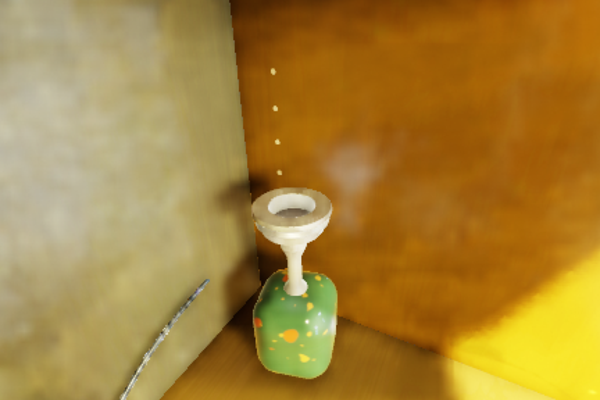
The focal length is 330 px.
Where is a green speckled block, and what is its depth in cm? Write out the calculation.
Location: (302, 349)
Edge pixels: (293, 187), (296, 376)
Apparent size = √((296 - 293)² + (376 - 187)²) = 189 px
Real size ≈ 16.9 cm
Distance from the camera = focal length × real size / apparent size = 330 × 16.9 / 189 = 29.5 cm
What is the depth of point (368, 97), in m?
0.257
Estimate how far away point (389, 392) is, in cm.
30.0
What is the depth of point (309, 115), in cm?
28.8
